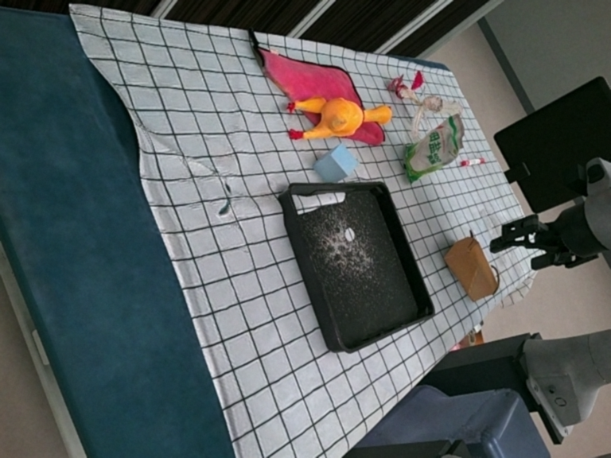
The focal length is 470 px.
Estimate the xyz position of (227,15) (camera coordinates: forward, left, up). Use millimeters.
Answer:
(1231, 203, 560)

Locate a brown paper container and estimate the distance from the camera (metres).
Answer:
(466,250), 1.015 metres

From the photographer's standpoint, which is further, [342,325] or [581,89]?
[581,89]

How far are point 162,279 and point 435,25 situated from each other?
1707 millimetres

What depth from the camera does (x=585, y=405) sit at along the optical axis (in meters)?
1.039

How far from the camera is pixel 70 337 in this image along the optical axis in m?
0.488

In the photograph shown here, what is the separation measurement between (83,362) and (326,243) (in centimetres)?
42.8

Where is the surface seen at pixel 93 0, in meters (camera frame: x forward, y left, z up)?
(1.000, 0.452, 0.487)

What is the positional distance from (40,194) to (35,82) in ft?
0.495

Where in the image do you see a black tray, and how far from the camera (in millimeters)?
(353,312), 782 millimeters

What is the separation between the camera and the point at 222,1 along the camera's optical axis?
45.81 inches

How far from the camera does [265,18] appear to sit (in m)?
1.325

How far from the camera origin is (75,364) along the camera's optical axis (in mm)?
482

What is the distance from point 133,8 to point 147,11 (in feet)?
0.102

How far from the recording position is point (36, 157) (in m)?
0.536

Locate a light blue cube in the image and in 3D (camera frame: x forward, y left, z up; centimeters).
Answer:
(330, 168), at (84.7, -4.5, 11.0)

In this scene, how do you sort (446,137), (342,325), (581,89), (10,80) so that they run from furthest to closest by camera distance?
(581,89) > (446,137) > (342,325) > (10,80)

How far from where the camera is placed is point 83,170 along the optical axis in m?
0.568

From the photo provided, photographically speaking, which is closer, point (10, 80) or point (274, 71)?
point (10, 80)

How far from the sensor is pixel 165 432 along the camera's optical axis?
515 mm

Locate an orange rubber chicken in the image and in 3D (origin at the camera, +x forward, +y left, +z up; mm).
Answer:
(347, 115), at (879, -78, 212)
